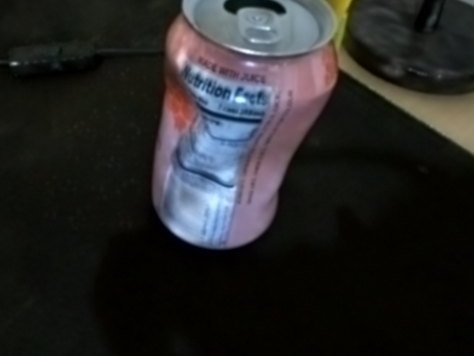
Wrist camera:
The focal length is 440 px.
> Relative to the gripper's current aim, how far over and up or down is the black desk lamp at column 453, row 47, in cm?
Right 20 centimetres and up 3 centimetres.
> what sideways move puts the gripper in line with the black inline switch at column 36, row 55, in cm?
Left 10 centimetres.
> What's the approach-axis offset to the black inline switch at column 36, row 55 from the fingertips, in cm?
24 centimetres.
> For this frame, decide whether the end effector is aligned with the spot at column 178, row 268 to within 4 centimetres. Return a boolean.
False
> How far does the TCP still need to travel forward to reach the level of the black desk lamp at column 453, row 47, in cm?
25 centimetres.
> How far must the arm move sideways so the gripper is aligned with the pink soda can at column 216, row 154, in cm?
Right 1 centimetre.
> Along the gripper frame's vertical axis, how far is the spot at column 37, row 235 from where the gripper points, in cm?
The up/down move of the end effector in its own frame that lines it up with the spot at column 37, row 235 is 6 centimetres down.
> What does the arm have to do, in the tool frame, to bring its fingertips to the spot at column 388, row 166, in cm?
Move the gripper 12 centimetres to the right, 4 centimetres down and 18 centimetres forward.
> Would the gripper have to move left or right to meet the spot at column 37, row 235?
Left.
